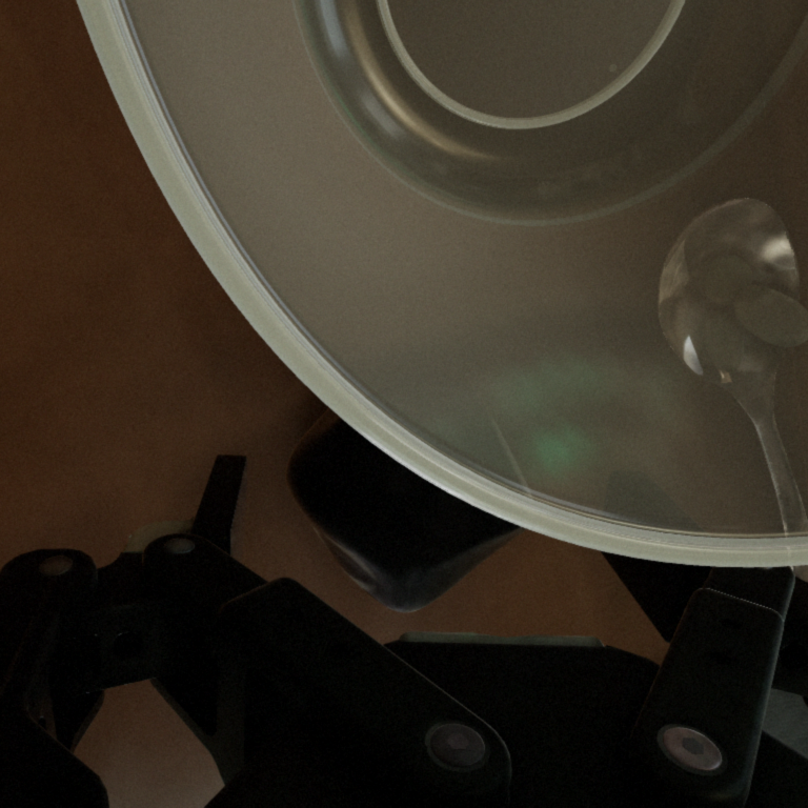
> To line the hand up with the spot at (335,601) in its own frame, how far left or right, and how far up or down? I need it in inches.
0.8 to the left, 2.5 down
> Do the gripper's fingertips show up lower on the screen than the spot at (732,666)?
no
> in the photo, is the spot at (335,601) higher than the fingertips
no
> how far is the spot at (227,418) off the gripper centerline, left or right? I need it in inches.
2.0 to the left
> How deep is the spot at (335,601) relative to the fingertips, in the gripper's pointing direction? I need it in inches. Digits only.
1.4
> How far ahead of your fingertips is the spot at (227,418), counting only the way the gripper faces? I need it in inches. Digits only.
1.1
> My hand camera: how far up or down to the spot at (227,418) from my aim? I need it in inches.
0.2 up
